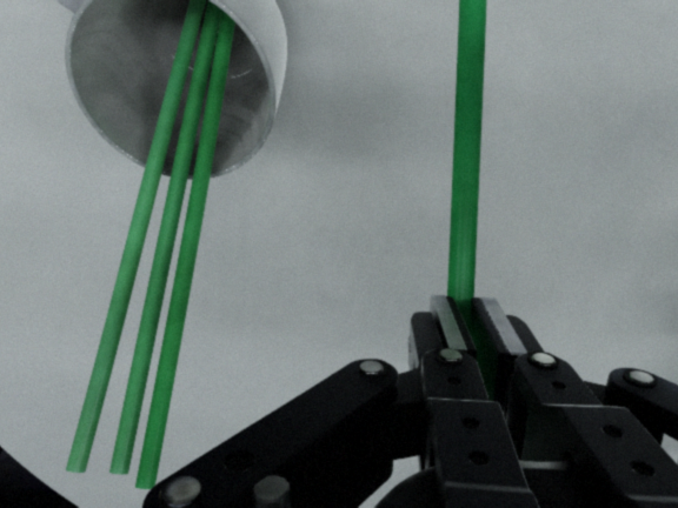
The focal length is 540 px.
Operator: Work out how far the green straw at (x=462, y=293) is from the camera's viewpoint. Use centimeters. Use a full sentence.
Robot: The green straw at (x=462, y=293) appears at a camera distance of 16.1 cm.
Operator: Based on this photo, what's the distance between the green straw at (x=462, y=293) and the point at (x=37, y=299), in centimeters? Use a full sentence.
Robot: The distance of the green straw at (x=462, y=293) from the point at (x=37, y=299) is about 42.7 cm.
Operator: Looking at this photo, what's the depth of the point at (x=44, y=48), in centimeters? Answer in a sentence.
Robot: The camera's distance to the point at (x=44, y=48) comes out to 32.5 cm.
Operator: Which one is closer up, the point at (x=37, y=299) or the point at (x=666, y=260)? Use a full sentence.
Robot: When the point at (x=37, y=299) and the point at (x=666, y=260) are compared by distance to the camera, the closer is the point at (x=666, y=260).
